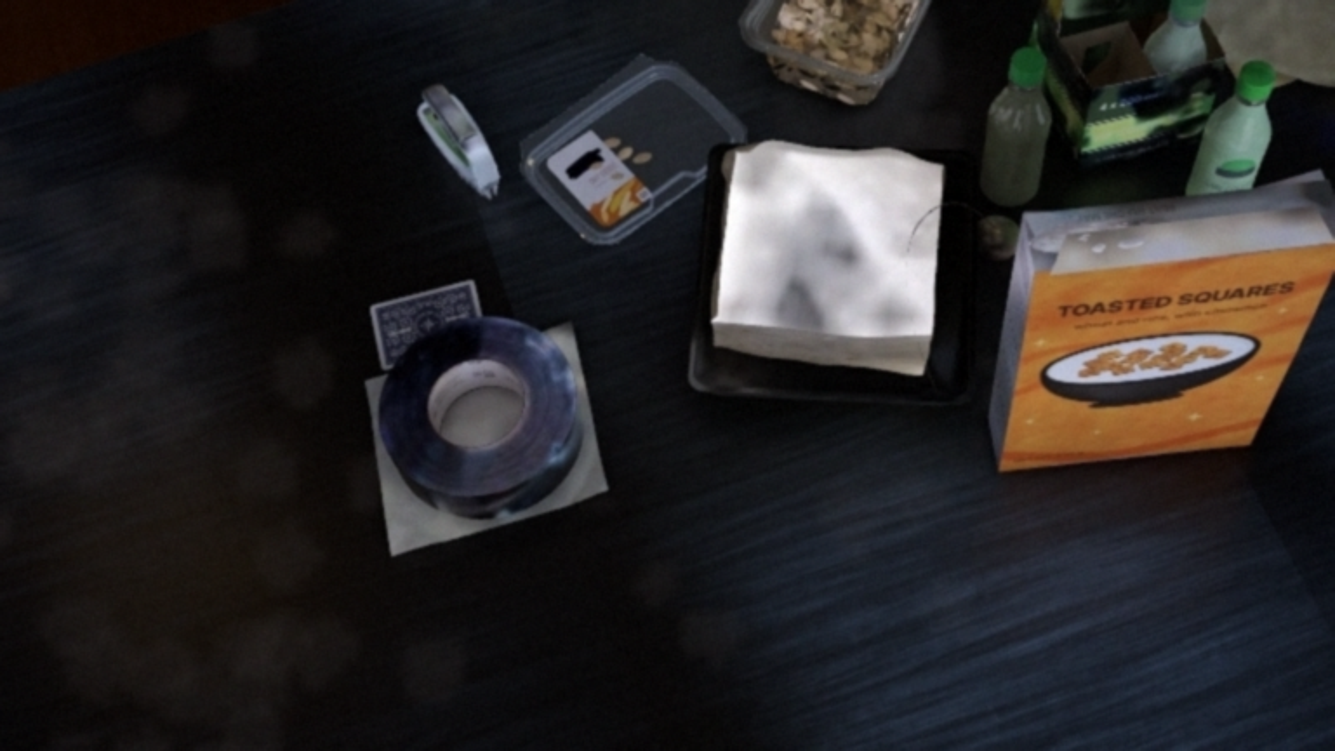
Prompt: need width of the clear plastic lid located at <661, 99>
Measure in metres. Reply in plain English.
Response: It measures about 0.17 metres.

Prompt: Measure the width of the tape roll located at <405, 428> from the image. Measure in metres. Reply in plain English.
Response: About 0.15 metres, judging by the image.

Prompt: Tell me the distance between the camera and the tape roll located at <405, 428>. Measure in metres. Reply in plain English.
Response: 1.35 metres or so.

Prompt: Measure how far the cereal box located at <1186, 275> and the tape roll located at <405, 428> are from each other. Measure in metres. Reply in plain English.
Response: About 0.59 metres apart.

